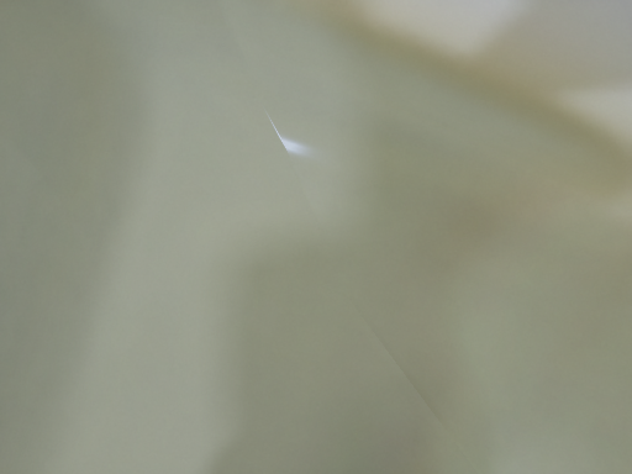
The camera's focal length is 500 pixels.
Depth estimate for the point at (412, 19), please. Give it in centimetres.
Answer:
Approx. 7.3 centimeters
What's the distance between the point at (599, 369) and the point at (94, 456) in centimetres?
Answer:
Approx. 16.9 centimeters
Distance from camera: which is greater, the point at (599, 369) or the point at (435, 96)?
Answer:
The point at (599, 369)
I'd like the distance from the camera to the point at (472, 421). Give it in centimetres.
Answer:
Approx. 17.7 centimeters
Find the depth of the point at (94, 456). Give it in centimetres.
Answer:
Approx. 14.3 centimeters
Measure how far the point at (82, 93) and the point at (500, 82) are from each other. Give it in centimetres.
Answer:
Approx. 8.3 centimeters
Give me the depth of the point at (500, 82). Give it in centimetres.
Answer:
Approx. 8.4 centimeters
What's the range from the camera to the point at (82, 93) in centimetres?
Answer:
Approx. 10.6 centimeters
